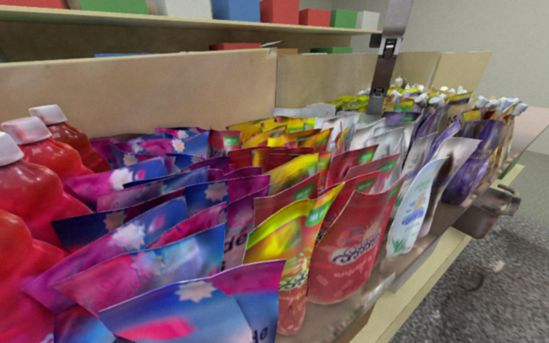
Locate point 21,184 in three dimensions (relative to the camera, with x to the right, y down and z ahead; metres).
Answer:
(-0.226, 0.012, 0.180)

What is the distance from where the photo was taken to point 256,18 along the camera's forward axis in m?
1.681

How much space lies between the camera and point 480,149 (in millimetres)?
426

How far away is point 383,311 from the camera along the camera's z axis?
24.67 inches

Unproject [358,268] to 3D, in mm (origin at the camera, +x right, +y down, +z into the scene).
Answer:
(106, 122, 253)

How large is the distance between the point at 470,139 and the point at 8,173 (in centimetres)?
58.6

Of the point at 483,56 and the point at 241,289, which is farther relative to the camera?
the point at 483,56

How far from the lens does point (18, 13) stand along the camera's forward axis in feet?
3.478

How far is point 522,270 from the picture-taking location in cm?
123.2

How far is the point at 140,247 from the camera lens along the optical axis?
0.195 metres

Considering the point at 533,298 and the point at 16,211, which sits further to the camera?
the point at 533,298

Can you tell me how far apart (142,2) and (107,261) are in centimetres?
174.8

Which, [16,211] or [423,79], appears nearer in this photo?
[16,211]

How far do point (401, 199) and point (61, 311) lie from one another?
0.505m

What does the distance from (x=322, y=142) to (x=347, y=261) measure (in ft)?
0.731

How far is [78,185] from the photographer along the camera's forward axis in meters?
0.251

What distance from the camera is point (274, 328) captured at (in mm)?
188
